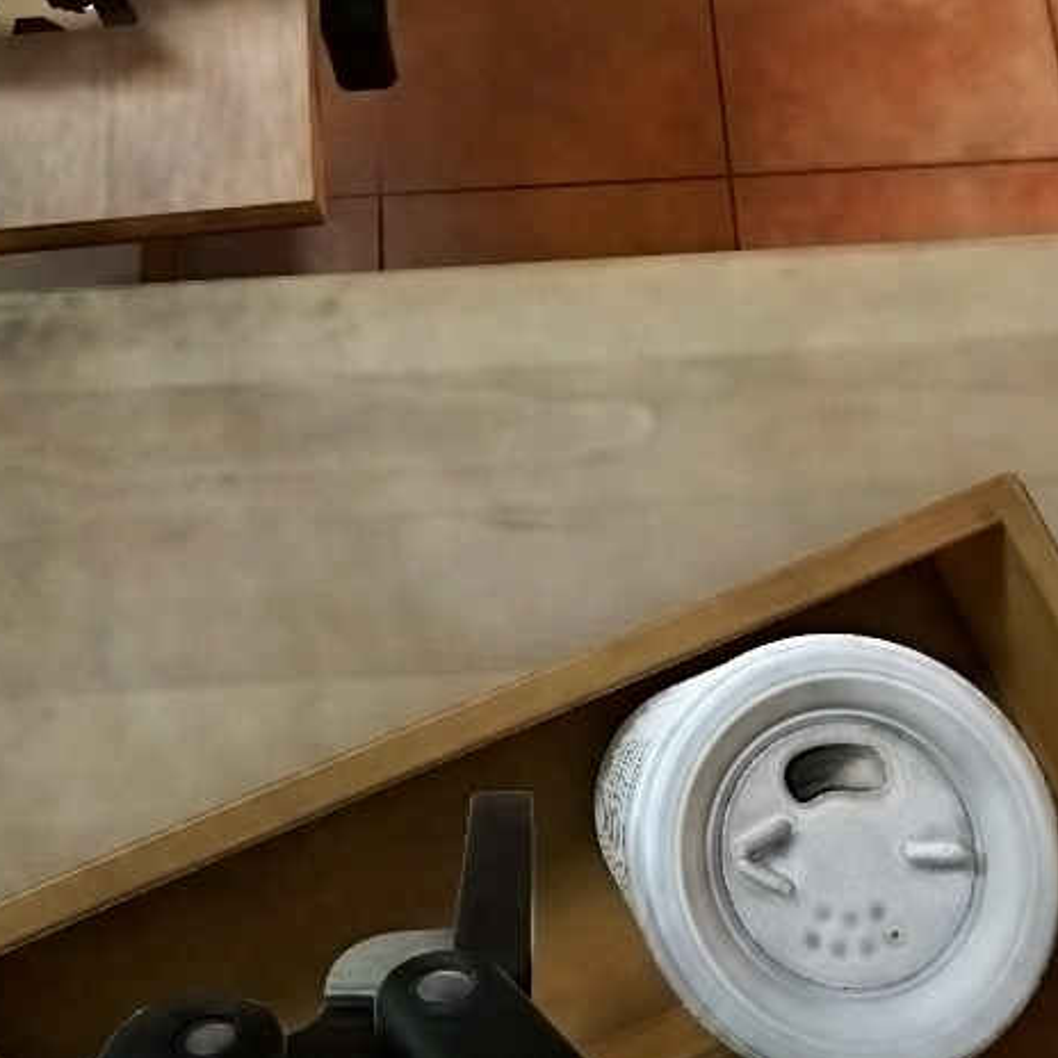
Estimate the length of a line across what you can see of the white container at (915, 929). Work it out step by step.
Actual size ≈ 4.9 cm
Opposite edges: (652, 955), (1037, 763)
Size in pixels = sqrt((1037 - 652)^2 + (955 - 763)^2) = 430 px
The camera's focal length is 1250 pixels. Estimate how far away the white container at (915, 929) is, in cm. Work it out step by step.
Depth = focal length * actual size / size in pixels = 1250 * 4.9 / 430 = 14.2 cm
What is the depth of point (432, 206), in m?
1.288
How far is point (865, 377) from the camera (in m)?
0.283
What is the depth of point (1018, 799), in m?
0.143
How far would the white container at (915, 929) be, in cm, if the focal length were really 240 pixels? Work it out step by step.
Depth = focal length * actual size / size in pixels = 240 * 4.9 / 430 = 2.7 cm
